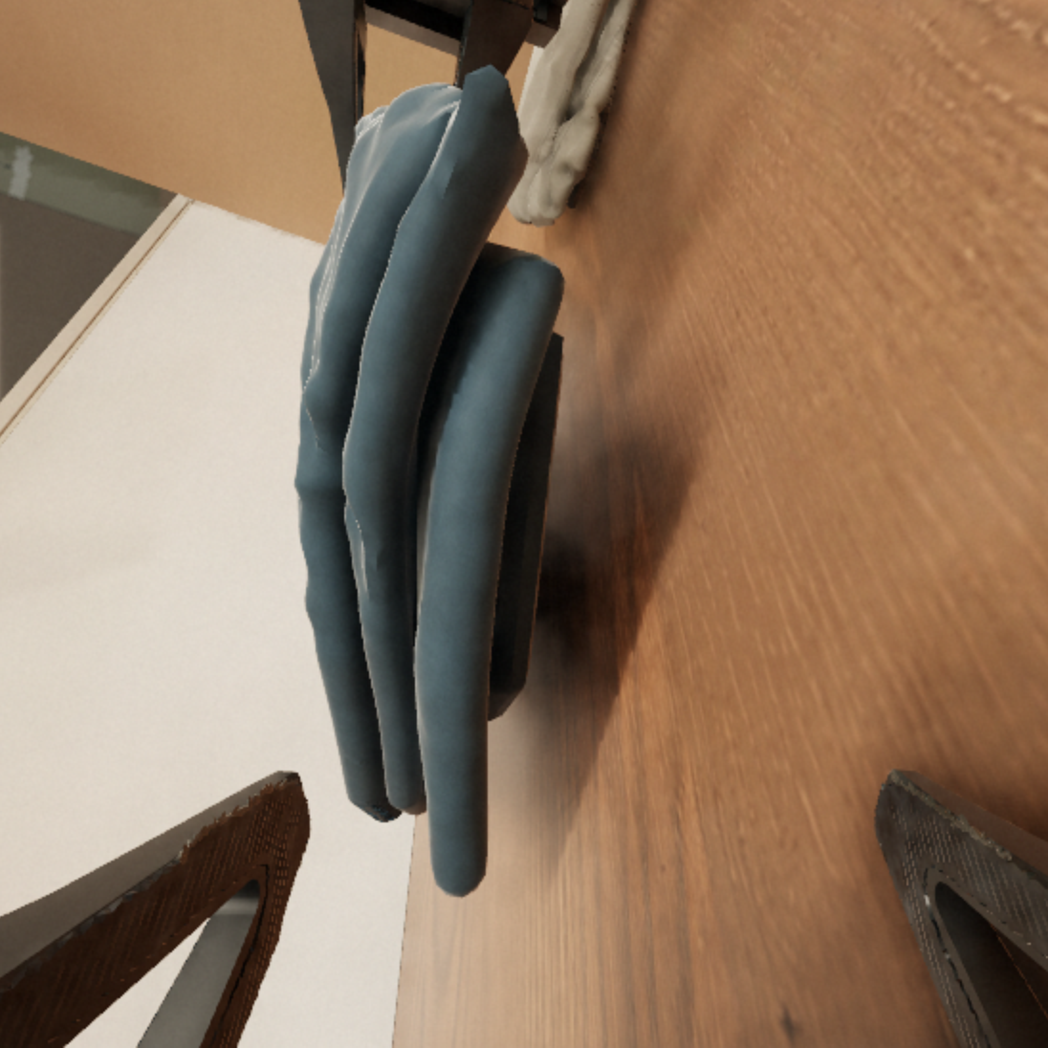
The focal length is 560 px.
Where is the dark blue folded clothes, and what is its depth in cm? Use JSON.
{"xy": [436, 643], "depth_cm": 13.7}
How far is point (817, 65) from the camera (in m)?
0.172
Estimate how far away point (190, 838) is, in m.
0.068
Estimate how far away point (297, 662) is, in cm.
45.9
